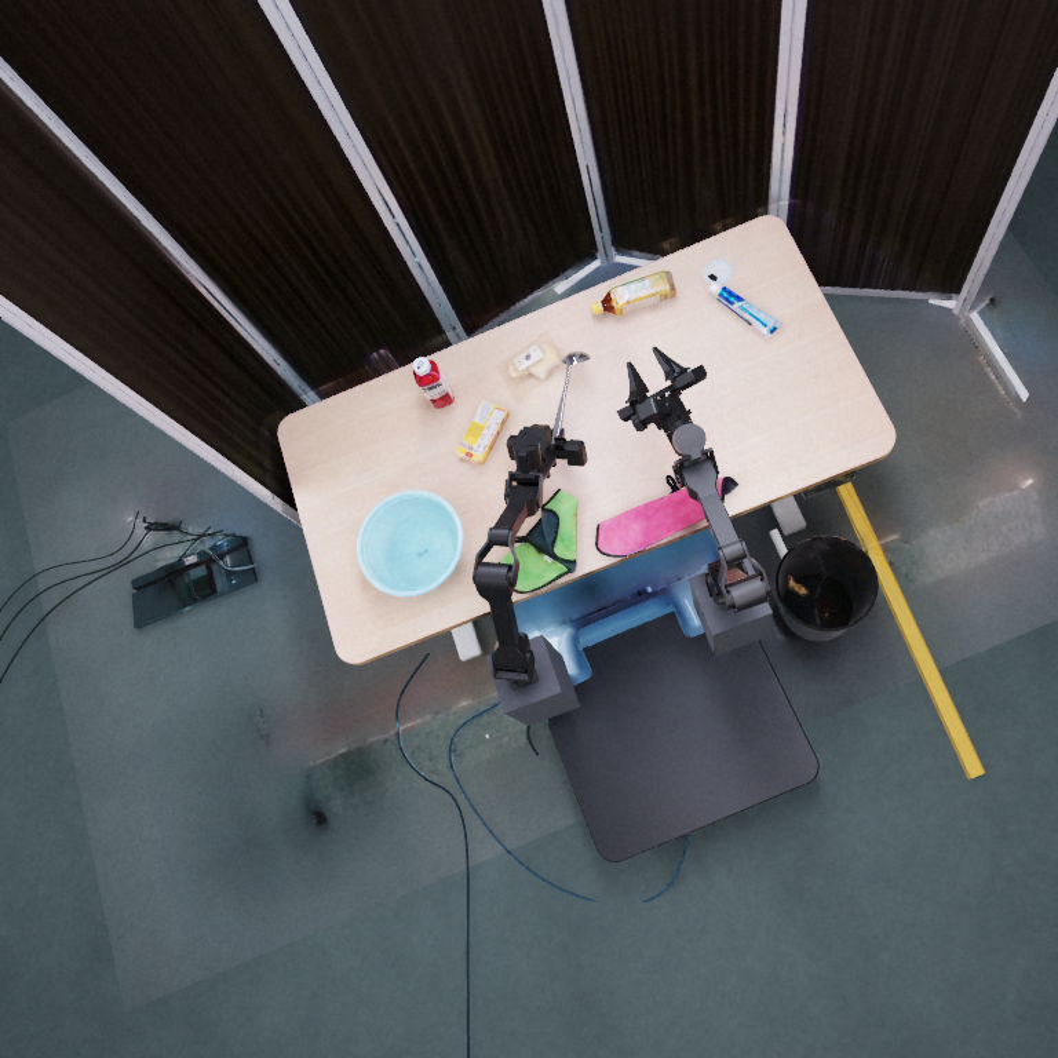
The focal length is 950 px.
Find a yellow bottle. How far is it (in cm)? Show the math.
Position in the image: (645, 288)
Edge pixels: (600, 307), (674, 282)
Apparent size = √((674 - 600)² + (307 - 282)²) = 78 px
Real size ≈ 19.1 cm
Depth = focal length × real size / apparent size = 950 × 19.1 / 78 = 232.6 cm
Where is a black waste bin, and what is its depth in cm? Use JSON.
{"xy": [823, 584], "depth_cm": 275.3}
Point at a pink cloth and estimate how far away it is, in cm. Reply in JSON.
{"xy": [659, 522], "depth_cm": 218.0}
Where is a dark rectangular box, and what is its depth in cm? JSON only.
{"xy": [172, 590], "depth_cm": 315.5}
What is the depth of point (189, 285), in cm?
236.8
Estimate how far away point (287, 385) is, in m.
2.92
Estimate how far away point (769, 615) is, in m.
2.10
